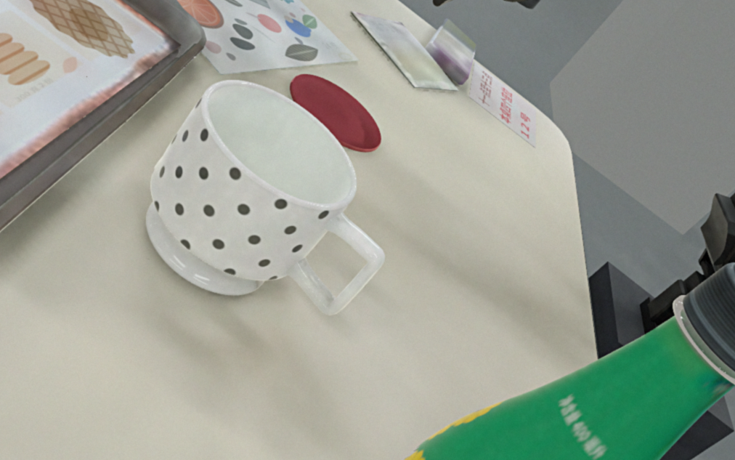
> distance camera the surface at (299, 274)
~40.9cm
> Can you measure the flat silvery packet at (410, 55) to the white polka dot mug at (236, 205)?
~51.6cm
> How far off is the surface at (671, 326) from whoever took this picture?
~23.0cm
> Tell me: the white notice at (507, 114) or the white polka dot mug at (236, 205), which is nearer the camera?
the white polka dot mug
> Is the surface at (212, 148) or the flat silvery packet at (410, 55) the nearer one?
the surface at (212, 148)
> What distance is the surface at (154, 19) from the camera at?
~56.8cm
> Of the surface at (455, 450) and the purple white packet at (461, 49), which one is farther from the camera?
the purple white packet at (461, 49)
